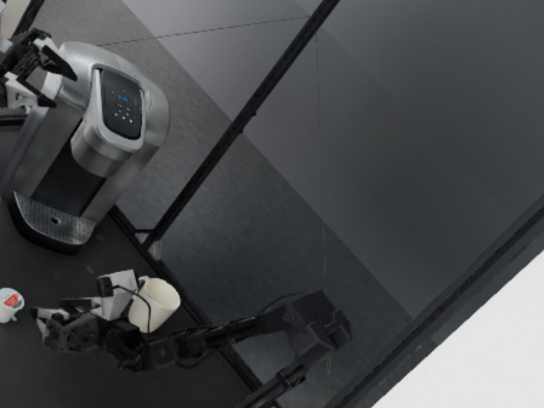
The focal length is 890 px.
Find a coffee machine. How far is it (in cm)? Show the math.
Location: (73, 162)
Edge pixels: (56, 209), (128, 60)
Size in the image = √((128 − 56)² + (209 − 60)²) = 165 px
Actual size ≈ 33.9 cm
Depth = focal length × actual size / size in the image = 890 × 33.9 / 165 = 182.9 cm
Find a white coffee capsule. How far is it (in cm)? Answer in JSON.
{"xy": [12, 299], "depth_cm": 156.5}
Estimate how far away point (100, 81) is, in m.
1.718
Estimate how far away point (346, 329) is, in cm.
121.3
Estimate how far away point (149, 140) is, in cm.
174.0
